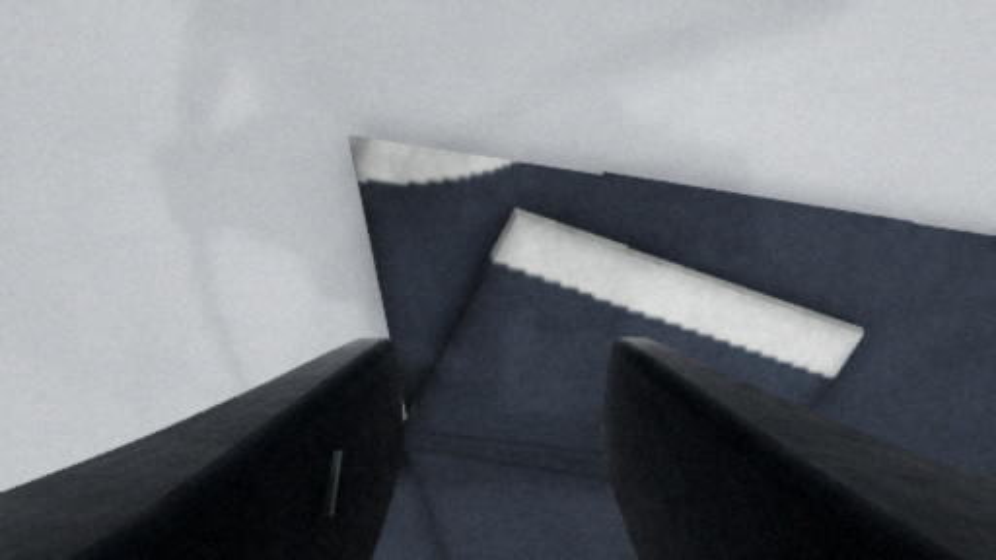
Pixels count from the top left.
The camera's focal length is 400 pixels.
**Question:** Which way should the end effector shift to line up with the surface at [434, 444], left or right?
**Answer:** The surface at [434, 444]? left.

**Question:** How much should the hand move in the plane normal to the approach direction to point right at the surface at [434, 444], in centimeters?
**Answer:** You'd move 2.1 centimeters left and 4.5 centimeters down.

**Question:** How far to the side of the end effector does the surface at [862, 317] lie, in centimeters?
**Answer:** Around 9.7 centimeters right.

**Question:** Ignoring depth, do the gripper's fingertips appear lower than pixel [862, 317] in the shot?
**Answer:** Yes.

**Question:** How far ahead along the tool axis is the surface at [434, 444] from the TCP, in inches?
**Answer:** I'd say 1.8 inches.

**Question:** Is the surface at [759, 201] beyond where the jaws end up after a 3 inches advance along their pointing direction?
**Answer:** No.

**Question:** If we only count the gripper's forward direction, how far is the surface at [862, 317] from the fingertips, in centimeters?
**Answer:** Close to 4.1 centimeters.

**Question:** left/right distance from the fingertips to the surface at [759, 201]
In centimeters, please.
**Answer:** Best guess: 6.4 centimeters right.

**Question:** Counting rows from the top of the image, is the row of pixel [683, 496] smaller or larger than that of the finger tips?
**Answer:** The row number is larger for pixel [683, 496].

